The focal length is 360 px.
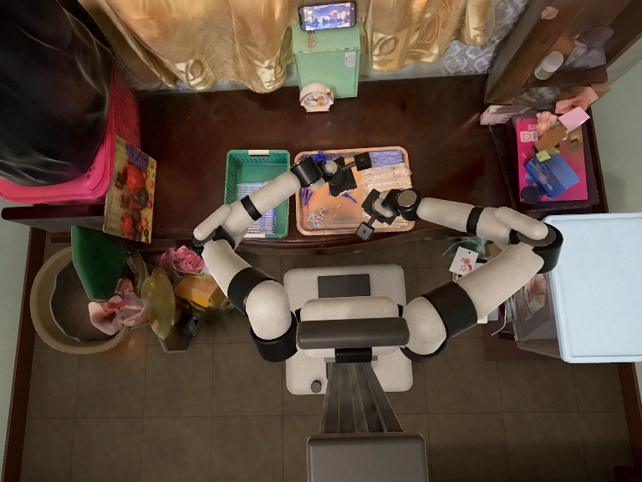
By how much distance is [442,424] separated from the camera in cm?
146.0

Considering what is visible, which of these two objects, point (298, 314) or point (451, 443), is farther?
point (451, 443)

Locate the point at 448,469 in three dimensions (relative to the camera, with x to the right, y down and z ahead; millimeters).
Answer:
(509, 910, 1431)

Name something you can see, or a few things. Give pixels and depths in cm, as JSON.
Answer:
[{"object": "mint green box", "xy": [342, 43], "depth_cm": 105.8}, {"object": "picture board", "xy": [139, 191], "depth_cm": 118.9}, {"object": "shallow rectangular tray", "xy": [338, 226], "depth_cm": 121.3}, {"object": "green basket", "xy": [243, 173], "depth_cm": 126.3}]

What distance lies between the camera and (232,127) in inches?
51.18

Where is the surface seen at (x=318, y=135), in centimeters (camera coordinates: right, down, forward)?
(-0.7, -37.7, 127.7)

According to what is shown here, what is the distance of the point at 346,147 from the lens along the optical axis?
1.26 meters

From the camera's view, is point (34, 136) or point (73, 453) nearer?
point (34, 136)

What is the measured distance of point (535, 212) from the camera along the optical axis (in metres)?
1.19

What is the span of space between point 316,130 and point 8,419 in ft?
5.63

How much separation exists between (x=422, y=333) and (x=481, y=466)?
120.8 centimetres

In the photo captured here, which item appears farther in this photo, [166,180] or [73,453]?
[73,453]

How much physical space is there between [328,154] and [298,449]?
1.19 m

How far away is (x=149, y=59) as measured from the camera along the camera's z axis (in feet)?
3.63

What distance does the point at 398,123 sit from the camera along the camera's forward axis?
1268 mm

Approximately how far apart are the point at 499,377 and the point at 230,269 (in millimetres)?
1297

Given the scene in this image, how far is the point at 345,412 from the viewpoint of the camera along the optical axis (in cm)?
49.5

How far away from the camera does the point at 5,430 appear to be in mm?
1468
